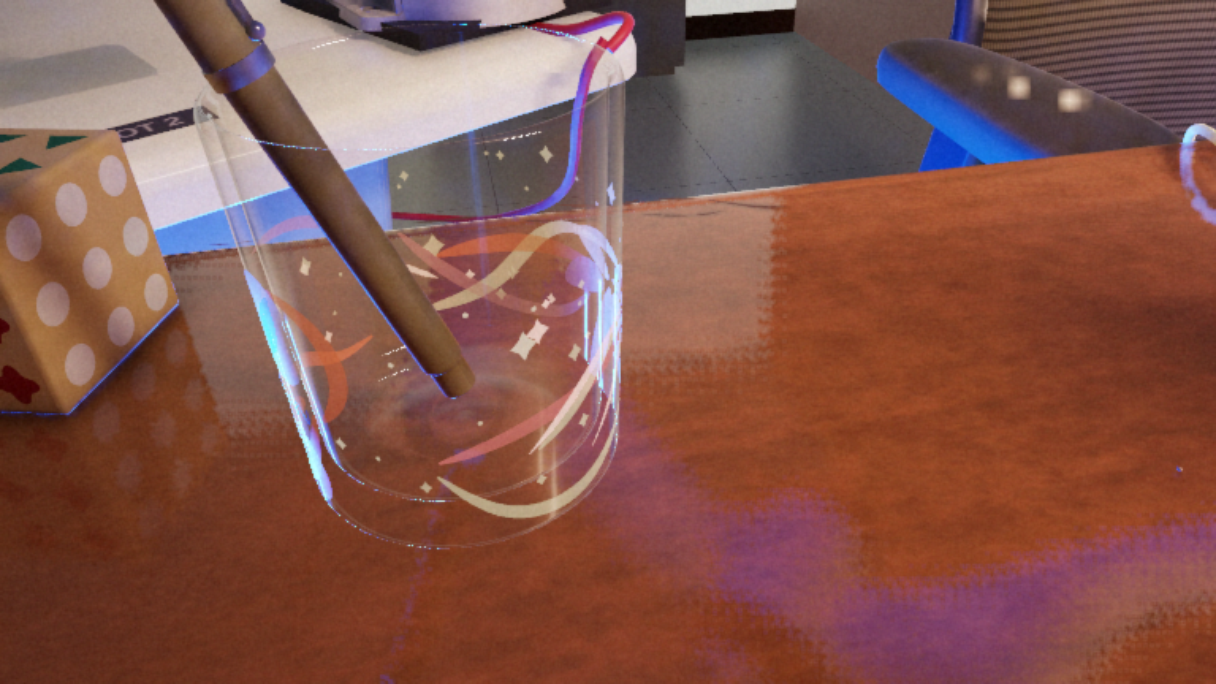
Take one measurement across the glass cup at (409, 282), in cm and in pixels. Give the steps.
Real span: about 11.4 cm
Endpoints: (409, 25), (409, 546)
Apparent span = 546 - 25 = 521 px
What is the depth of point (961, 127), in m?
0.60
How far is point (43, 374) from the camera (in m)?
0.21
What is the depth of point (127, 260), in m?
0.24
